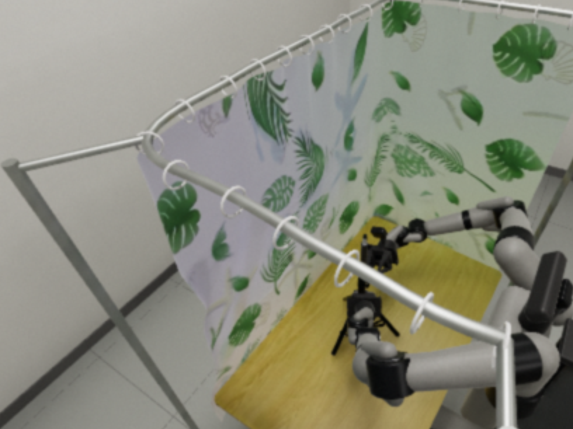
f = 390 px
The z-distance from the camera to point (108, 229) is 2.10 metres.
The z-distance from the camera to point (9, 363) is 1.90 metres.
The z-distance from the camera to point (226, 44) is 2.34 metres.
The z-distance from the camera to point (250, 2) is 2.38 metres.
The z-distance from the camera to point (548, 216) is 1.32 metres.
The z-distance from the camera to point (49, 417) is 1.99 metres.
